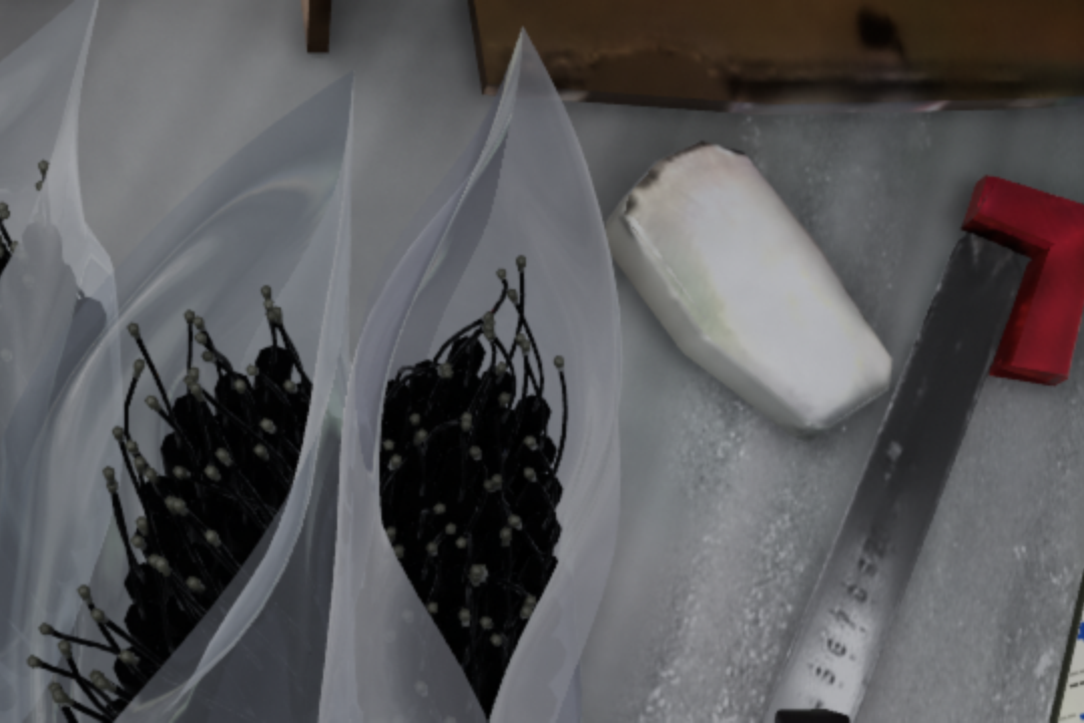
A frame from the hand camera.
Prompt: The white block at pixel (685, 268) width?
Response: 6.0cm

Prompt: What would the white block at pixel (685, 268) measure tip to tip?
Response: 10.6cm

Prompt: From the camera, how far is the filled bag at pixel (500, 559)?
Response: 35.3cm

